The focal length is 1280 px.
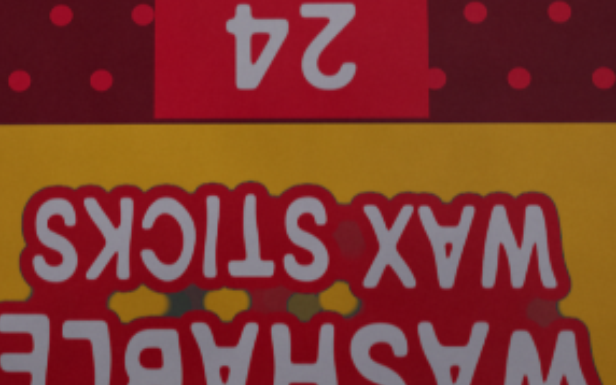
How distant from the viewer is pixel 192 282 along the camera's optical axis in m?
0.114

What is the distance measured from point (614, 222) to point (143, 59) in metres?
0.044

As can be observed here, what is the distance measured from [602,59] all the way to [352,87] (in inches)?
0.88

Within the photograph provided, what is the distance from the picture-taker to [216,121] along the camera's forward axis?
114 mm

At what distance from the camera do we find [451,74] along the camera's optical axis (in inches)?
4.56

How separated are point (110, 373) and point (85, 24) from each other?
3.1 cm

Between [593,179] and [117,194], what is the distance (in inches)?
1.66

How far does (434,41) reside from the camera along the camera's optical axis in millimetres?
116

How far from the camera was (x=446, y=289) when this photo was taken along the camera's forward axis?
0.115 metres

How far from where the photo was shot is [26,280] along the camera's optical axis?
113 mm

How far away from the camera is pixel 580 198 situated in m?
0.116

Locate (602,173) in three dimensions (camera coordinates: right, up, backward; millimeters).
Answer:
(26, 2, -116)

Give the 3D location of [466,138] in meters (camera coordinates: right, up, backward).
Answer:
(0.014, 0.005, -0.116)

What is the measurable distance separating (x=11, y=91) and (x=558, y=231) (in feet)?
0.165

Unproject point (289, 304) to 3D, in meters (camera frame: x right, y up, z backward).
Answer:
(-0.002, -0.010, -0.114)

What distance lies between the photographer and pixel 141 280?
0.113 m

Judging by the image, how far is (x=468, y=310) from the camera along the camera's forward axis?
115mm
